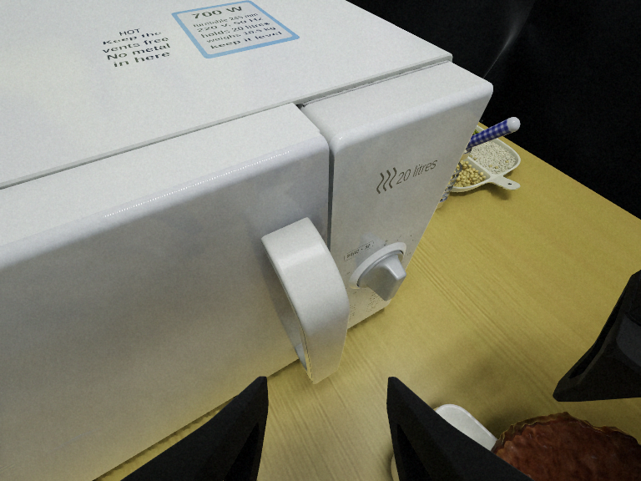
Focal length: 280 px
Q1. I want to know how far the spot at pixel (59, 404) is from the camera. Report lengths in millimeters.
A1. It's 121 millimeters away.

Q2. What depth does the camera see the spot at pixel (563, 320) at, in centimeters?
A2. Roughly 31.4 centimeters.

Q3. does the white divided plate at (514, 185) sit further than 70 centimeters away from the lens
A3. No

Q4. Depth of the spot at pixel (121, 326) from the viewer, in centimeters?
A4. Its depth is about 10.5 centimeters.

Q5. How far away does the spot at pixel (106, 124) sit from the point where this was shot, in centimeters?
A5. Roughly 9.5 centimeters.

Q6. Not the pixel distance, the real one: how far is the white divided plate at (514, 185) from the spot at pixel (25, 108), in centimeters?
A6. I'd say 49.0 centimeters.

